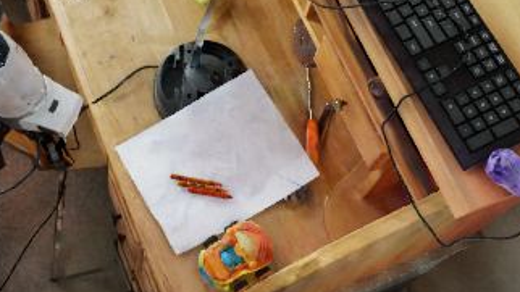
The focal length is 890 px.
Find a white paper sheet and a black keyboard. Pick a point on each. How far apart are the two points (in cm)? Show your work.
White paper sheet: at (233, 144), depth ~ 148.9 cm
Black keyboard: at (472, 97), depth ~ 111.8 cm
Difference across the image ~ 30.9 cm
Depth difference = 148.9 - 111.8 = 37.1 cm
Distance = sqrt(difference across the image**2 + depth difference**2) = sqrt(30.9**2 + 37.1**2) = 48.3 cm
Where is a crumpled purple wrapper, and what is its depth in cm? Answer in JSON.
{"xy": [504, 165], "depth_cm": 106.0}
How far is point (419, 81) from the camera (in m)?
1.129
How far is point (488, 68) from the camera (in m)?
1.134
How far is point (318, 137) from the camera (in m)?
1.547
